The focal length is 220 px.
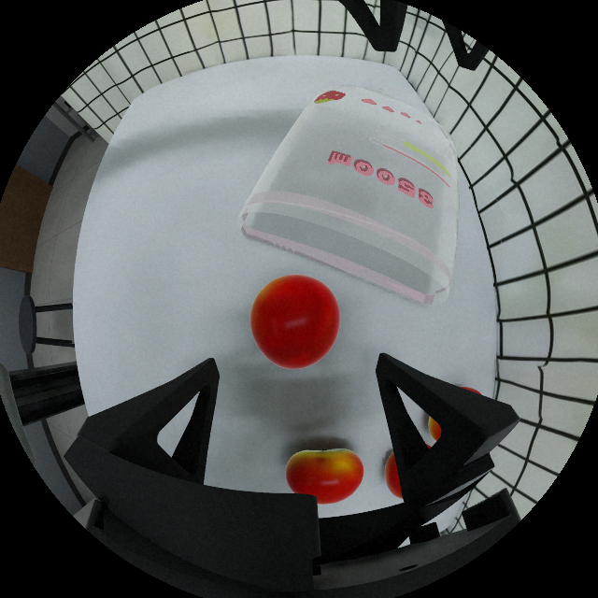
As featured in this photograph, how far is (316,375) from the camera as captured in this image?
0.200m

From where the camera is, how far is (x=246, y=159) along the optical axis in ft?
0.714

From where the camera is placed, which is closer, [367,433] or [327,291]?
[327,291]

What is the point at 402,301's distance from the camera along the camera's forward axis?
0.207 meters

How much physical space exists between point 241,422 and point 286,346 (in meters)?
0.123

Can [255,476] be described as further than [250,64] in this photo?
No

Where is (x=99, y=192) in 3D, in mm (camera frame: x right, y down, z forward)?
(-326, -174, 215)

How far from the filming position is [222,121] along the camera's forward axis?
22.4 cm

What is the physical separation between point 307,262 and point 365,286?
0.204 ft

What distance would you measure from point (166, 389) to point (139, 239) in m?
0.230

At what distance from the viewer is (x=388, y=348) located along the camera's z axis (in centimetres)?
20.3

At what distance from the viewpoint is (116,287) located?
0.204 meters

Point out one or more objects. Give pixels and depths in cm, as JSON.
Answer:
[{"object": "translucent bag", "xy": [391, 174], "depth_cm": 12.9}, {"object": "tomato", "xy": [346, 472], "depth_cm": 13.6}]

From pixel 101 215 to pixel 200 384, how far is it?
12.84 inches

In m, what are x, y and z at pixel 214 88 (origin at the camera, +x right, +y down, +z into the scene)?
(-0.151, -0.377, 0.233)

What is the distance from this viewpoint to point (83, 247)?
207mm

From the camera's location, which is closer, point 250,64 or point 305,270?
point 305,270

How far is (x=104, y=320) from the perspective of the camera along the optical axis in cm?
20.0
